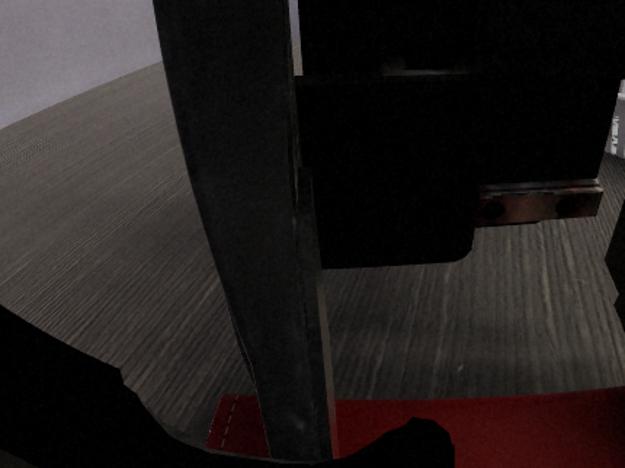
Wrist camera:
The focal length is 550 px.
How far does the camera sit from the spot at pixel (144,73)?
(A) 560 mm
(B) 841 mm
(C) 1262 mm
A
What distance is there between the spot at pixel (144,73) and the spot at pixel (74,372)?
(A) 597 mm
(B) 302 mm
A
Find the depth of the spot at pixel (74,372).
17 mm.
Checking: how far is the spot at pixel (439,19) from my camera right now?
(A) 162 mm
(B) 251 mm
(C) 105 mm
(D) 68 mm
C
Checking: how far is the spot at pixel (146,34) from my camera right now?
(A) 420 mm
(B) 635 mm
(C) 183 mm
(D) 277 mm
B
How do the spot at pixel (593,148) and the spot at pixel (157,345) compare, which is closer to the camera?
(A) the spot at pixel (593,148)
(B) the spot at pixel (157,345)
A
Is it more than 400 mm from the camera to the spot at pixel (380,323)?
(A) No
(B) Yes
A
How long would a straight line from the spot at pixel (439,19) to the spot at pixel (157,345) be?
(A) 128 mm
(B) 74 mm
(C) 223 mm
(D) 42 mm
A
